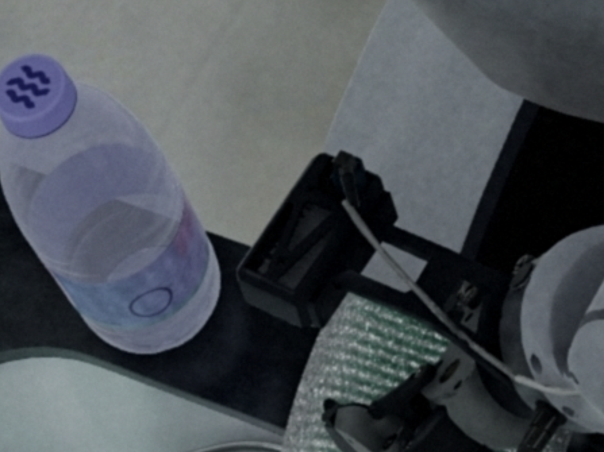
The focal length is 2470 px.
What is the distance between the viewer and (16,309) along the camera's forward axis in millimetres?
1204

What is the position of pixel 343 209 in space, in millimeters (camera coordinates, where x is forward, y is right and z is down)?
(997, 17, -7)

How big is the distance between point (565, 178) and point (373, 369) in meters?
0.612

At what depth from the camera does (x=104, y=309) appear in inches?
44.27

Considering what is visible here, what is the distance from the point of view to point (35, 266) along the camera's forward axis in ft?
3.981

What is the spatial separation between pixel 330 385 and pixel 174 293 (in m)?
0.083

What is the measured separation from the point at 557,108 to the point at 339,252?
265 mm

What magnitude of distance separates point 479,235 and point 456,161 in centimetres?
5.7

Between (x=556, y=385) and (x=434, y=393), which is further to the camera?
(x=434, y=393)

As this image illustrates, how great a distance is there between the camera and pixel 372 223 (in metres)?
0.999

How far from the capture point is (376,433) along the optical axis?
3.487 ft

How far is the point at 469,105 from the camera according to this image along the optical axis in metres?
1.675

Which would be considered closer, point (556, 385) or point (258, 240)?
point (556, 385)

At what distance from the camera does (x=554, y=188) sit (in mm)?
1700

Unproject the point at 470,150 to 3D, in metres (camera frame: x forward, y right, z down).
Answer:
(1.660, 0.114, -0.051)

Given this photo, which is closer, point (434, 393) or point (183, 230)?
point (434, 393)

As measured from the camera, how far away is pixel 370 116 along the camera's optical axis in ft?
5.616

